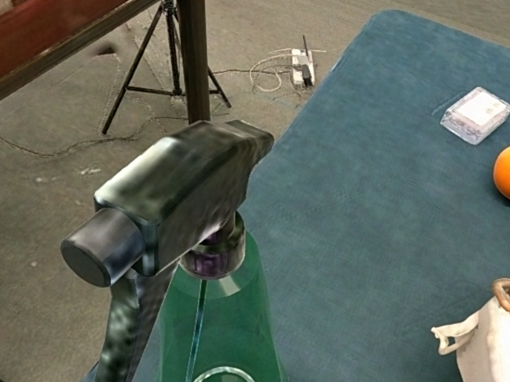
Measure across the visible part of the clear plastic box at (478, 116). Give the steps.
Physical size ≈ 6.4 cm
Edges: (456, 102), (496, 128)
Apparent size = sqrt((496 - 456)^2 + (128 - 102)^2) = 48 px
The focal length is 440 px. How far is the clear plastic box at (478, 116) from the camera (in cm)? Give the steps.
Distance = focal length * physical size / apparent size = 440 * 6.4 / 48 = 58.7 cm
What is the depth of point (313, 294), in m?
0.44
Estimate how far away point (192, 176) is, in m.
0.12
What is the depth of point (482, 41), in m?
0.75
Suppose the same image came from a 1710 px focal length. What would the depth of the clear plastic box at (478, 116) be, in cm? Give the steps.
Distance = focal length * physical size / apparent size = 1710 * 6.4 / 48 = 228.0 cm
